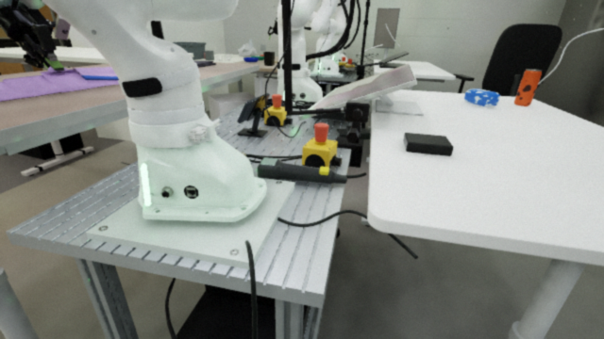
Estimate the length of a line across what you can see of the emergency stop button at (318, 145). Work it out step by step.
Actual span ~ 8.0 cm
Edge pixels: (303, 145), (336, 145)
Span in the image = 336 - 303 = 33 px
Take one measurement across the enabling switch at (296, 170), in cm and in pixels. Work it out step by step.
Actual span ~ 17.4 cm
Edge pixels: (257, 167), (340, 174)
Span in the image = sqrt((340 - 257)**2 + (174 - 167)**2) = 83 px
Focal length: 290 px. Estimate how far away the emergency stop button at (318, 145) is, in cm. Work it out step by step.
Depth = focal length * actual span / span in the image = 290 * 8.0 / 33 = 70.3 cm
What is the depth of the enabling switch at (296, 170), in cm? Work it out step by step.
Depth = focal length * actual span / span in the image = 290 * 17.4 / 83 = 60.8 cm
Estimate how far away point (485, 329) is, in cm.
111.5
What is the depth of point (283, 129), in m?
0.97
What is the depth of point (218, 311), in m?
0.89
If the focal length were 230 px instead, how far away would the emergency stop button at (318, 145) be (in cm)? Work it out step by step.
Depth = focal length * actual span / span in the image = 230 * 8.0 / 33 = 55.8 cm
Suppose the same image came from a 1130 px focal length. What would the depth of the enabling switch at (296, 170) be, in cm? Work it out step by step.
Depth = focal length * actual span / span in the image = 1130 * 17.4 / 83 = 236.9 cm
